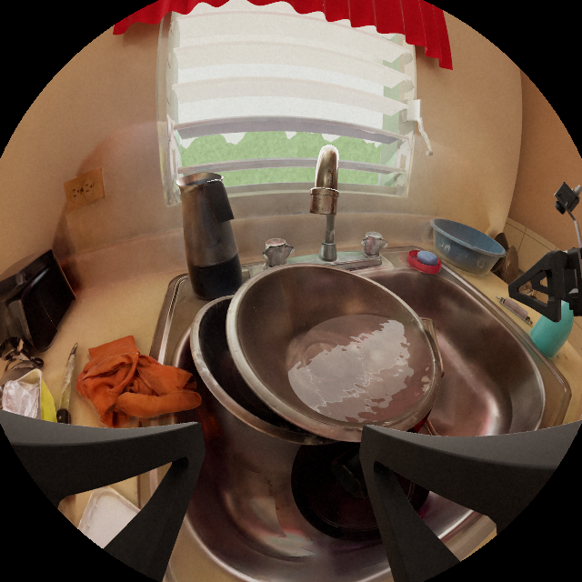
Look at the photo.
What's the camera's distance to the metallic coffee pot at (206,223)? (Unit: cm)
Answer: Roughly 28.6 cm.
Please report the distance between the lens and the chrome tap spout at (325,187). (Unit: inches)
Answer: About 6.4 in.
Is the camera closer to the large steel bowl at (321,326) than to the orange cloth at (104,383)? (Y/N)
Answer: N.
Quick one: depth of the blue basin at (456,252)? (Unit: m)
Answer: It's 0.424 m away.
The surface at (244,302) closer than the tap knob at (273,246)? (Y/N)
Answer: Y.
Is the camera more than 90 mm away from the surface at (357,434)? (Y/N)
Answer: Y.
